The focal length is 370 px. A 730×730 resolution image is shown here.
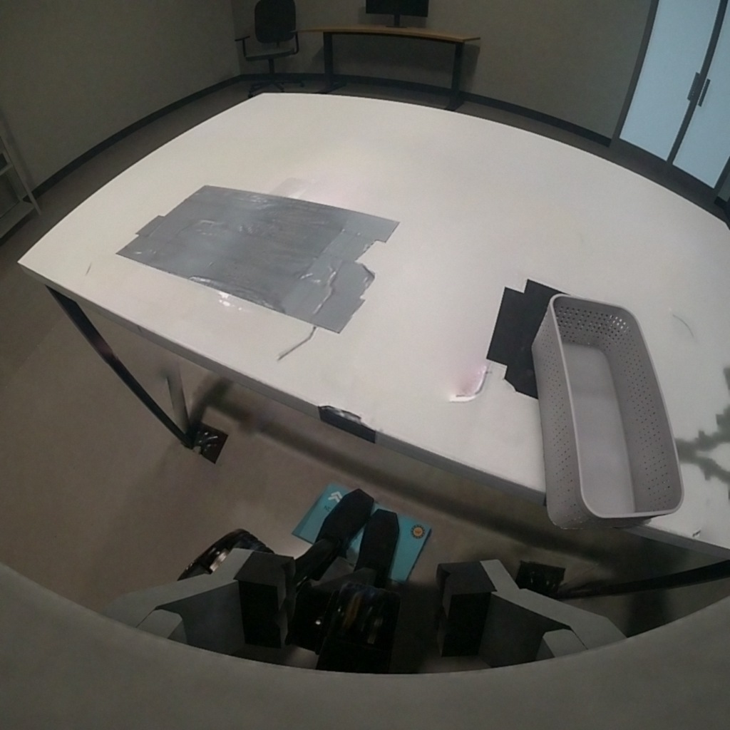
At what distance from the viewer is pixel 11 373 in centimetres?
115.5

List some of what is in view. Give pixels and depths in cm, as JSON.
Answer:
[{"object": "grey container", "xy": [619, 400], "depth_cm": 25.9}]

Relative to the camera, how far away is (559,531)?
872 millimetres

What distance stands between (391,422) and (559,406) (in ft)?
0.387

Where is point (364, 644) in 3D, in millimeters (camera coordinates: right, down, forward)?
(0, 330, 352)

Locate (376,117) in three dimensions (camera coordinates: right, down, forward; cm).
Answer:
(2.2, -48.4, 61.5)

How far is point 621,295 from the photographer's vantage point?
34.1 cm

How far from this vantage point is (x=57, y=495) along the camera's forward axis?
88.7cm

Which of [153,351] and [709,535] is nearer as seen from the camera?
[709,535]

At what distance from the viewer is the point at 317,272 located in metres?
0.347

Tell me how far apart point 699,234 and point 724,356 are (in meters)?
0.329

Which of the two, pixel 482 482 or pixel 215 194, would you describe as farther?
pixel 215 194

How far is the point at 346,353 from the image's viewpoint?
0.293 m

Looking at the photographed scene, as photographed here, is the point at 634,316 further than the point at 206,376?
No

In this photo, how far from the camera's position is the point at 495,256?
0.366 m

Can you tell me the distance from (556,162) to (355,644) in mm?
792

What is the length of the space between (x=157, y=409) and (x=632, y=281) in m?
0.999

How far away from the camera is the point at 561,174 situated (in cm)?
50.4
